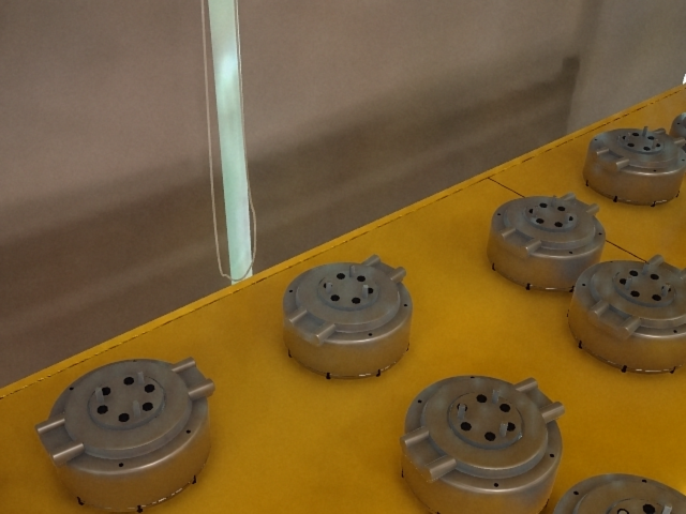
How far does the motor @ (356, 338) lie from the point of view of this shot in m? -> 0.531
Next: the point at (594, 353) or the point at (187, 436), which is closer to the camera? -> point at (187, 436)
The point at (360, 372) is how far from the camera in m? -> 0.546
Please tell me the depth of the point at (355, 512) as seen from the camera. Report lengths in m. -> 0.463
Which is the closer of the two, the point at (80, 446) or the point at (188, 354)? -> point at (80, 446)
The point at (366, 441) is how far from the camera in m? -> 0.507
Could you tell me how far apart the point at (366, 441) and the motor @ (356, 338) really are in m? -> 0.069
